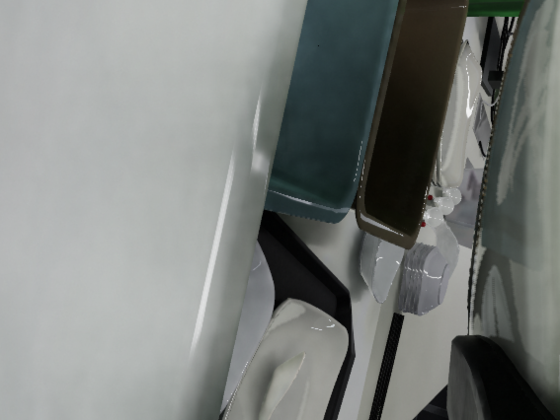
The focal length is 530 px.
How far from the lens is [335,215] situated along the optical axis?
1.145ft

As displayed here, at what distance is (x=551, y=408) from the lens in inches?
3.45

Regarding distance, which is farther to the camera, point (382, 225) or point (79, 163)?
point (382, 225)

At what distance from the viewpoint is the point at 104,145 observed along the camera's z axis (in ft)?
0.476

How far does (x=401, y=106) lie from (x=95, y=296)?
20.07 inches

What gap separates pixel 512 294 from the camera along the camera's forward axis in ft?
0.336

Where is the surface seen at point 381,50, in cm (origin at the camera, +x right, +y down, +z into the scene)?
(7.2, -11.2, 37.1)

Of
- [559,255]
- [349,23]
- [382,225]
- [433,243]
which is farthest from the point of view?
[433,243]

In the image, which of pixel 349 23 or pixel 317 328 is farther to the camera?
pixel 317 328

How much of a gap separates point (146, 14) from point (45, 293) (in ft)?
0.268

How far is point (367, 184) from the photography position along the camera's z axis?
0.594m

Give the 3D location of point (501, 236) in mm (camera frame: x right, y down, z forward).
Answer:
(47, 6, 112)

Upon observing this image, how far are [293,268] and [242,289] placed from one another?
38.0cm

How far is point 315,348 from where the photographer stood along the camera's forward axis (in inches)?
22.93

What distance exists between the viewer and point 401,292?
92.8 cm

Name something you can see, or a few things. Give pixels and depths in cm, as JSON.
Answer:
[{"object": "white spoon", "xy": [272, 398], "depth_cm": 46.8}, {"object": "white dish", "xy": [440, 273], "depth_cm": 92.1}]

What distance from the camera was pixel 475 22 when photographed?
112.8cm

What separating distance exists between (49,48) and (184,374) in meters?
0.101
